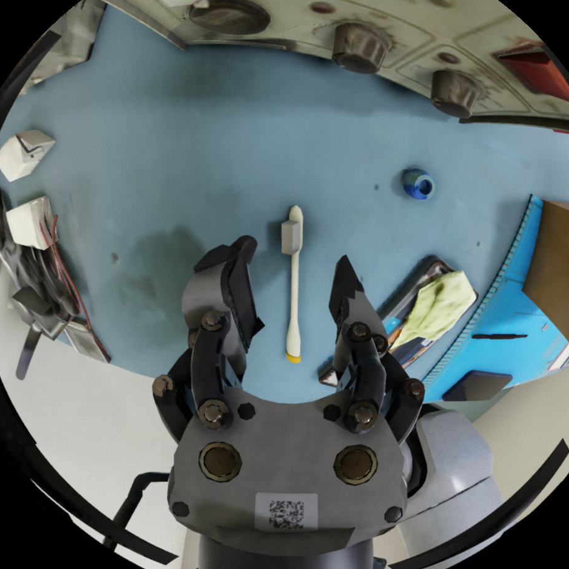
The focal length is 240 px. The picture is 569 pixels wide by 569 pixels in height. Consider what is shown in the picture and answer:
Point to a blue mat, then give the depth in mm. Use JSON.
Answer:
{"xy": [467, 356], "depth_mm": 228}

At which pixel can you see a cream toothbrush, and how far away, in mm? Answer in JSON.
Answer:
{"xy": [296, 231], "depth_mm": 146}

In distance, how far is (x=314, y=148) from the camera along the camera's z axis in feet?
0.419

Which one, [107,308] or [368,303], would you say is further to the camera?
[107,308]

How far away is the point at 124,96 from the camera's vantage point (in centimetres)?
10.2

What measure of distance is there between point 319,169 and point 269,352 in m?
0.170

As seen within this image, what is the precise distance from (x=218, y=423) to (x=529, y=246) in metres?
0.290

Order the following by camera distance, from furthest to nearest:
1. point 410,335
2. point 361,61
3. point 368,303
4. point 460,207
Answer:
1. point 410,335
2. point 460,207
3. point 368,303
4. point 361,61

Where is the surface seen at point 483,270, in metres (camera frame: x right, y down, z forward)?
(0.187, -0.011, 0.167)

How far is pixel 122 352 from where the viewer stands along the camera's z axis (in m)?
0.250

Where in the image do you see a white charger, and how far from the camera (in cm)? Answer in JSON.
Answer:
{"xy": [31, 229], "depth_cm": 13.2}

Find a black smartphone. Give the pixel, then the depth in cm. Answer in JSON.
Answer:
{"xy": [475, 389], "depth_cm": 26.4}

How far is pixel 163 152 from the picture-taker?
129mm

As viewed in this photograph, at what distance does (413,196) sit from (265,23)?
130mm

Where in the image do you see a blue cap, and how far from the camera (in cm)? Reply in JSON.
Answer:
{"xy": [423, 187], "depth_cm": 12.8}

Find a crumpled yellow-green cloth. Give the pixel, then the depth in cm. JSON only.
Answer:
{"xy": [446, 299], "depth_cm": 15.6}

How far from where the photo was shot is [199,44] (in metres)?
0.087

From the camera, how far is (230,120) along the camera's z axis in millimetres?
119

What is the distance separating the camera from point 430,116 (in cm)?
10.7

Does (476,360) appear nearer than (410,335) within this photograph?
No

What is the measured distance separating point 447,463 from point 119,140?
59.8 cm

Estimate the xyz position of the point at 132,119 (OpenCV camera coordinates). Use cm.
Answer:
(-10.9, -11.4, 11.3)

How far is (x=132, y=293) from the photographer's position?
0.195 meters
